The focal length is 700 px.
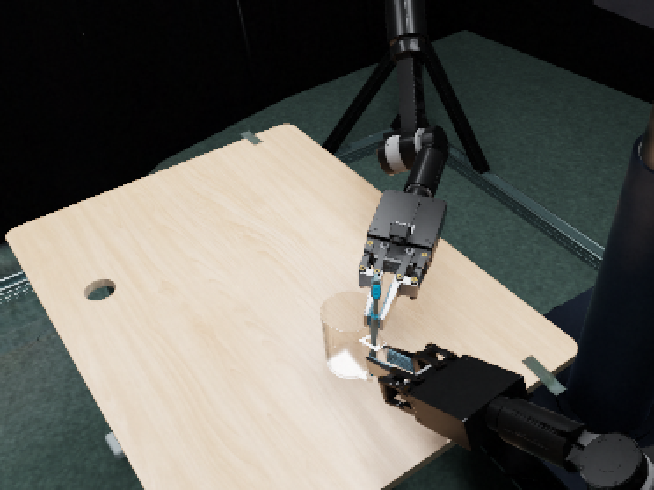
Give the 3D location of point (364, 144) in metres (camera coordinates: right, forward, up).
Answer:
(0.135, 2.510, 0.357)

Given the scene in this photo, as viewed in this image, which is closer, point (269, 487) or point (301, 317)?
point (269, 487)

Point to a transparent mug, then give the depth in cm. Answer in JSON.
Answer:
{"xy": [340, 325], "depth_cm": 99.6}

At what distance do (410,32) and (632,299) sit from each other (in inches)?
21.63

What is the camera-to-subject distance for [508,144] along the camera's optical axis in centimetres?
255.3

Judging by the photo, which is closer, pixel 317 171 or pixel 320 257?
pixel 320 257

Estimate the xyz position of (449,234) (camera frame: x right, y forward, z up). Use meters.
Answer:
(0.382, 2.183, 0.033)

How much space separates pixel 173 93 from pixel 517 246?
1.309 m

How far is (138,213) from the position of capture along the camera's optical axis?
4.206 feet

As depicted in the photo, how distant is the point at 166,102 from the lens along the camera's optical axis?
2.508 metres

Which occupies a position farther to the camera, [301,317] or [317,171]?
[317,171]

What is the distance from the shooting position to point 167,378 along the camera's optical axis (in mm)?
989

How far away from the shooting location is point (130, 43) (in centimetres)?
231.9

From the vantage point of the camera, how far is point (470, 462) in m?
1.567

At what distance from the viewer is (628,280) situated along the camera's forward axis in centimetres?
106.9

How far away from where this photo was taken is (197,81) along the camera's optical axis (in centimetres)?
256.0

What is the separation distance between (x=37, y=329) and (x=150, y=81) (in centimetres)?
93.6

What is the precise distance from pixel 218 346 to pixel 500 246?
51.21 inches
